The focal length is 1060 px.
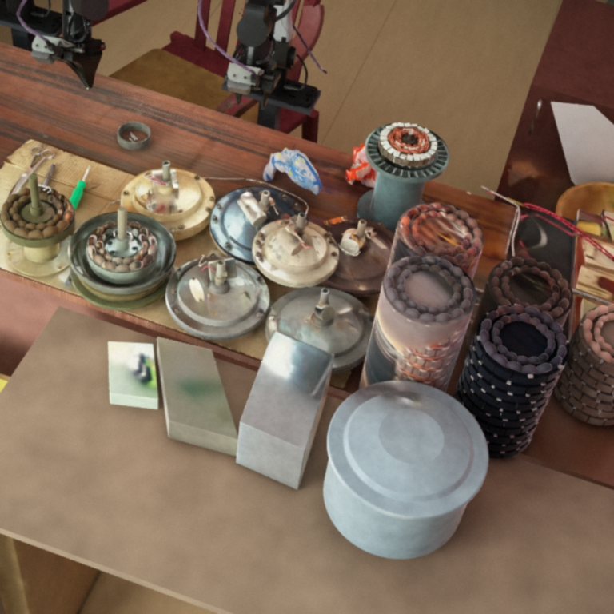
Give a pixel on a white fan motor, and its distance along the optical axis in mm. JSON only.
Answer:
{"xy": [315, 252], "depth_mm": 1920}

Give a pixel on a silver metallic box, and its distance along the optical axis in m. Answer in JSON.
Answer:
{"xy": [285, 368], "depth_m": 1.738}

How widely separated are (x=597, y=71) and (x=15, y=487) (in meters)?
1.751

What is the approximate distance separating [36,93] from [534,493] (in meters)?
1.357

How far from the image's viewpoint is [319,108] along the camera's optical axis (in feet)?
11.887

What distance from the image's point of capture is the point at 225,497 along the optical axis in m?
1.704

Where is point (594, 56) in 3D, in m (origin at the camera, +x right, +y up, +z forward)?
(0.725, 0.632, 2.674)

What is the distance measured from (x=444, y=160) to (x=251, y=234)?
0.401 meters

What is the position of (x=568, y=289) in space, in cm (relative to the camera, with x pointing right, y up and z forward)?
(45.0, 3.1, 182.7)

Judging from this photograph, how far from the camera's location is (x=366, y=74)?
3.774 m

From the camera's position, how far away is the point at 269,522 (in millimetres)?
1682

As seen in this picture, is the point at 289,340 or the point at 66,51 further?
the point at 66,51

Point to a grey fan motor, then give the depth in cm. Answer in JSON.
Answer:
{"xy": [240, 296], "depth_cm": 190.2}

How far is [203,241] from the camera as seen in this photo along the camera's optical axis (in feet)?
6.782

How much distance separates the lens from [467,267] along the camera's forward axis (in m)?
1.758

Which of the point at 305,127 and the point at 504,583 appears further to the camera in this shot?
the point at 305,127

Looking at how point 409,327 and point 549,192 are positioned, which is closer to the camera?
point 409,327

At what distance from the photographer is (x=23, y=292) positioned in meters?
2.021

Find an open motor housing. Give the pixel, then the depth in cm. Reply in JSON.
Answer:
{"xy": [111, 286], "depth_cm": 188.2}

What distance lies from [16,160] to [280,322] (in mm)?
696

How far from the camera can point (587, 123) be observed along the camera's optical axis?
2593 mm
